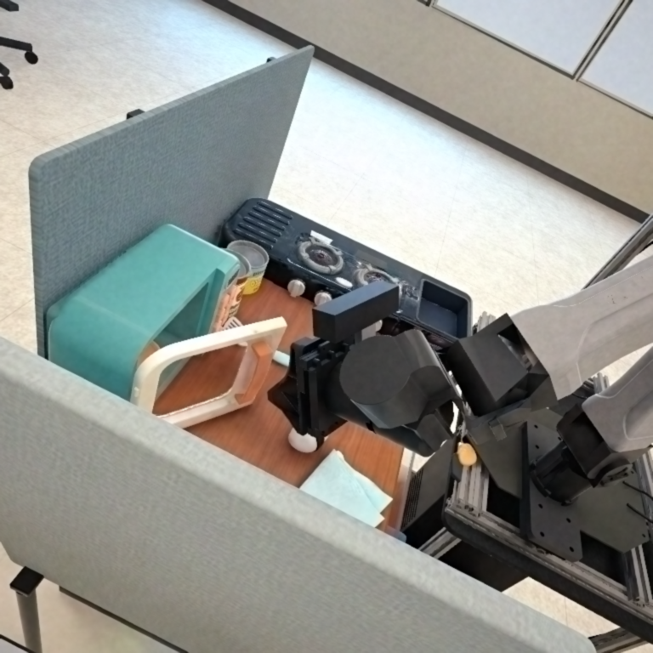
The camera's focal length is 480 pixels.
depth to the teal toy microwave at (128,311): 17.9 in
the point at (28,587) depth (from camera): 23.9 in
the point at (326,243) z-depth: 34.3 in
